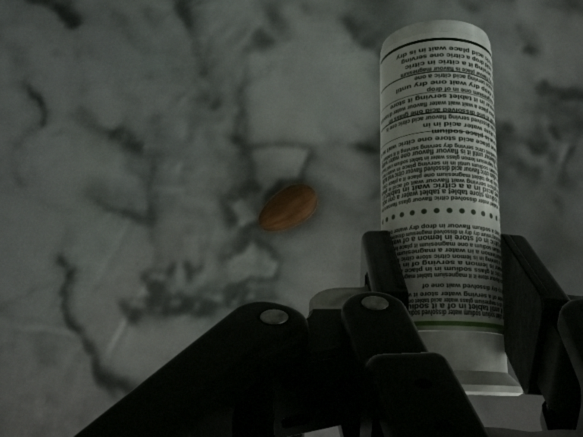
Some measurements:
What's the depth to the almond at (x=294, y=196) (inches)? 8.5 in.
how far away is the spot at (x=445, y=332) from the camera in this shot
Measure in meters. 0.151 m.
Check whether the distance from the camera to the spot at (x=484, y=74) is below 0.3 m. Yes.
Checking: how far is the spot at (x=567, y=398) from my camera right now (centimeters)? 12.7 cm.
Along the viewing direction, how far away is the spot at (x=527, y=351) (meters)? 0.141 m.
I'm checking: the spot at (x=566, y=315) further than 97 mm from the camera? Yes.
